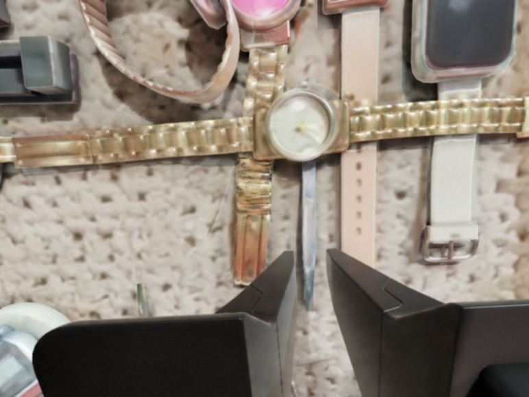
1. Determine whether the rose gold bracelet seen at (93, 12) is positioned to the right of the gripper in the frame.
no
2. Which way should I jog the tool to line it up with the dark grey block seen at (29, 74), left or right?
left
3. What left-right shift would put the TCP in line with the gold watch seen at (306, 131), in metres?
left: 0.001 m
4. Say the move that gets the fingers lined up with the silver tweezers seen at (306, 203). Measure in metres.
left: 0.000 m, up: 0.017 m
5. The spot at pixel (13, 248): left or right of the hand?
left
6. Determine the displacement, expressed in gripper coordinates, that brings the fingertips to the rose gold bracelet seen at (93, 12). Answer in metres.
left: 0.090 m, up: 0.098 m, forward: 0.032 m
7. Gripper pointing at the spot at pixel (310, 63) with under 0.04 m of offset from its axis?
no
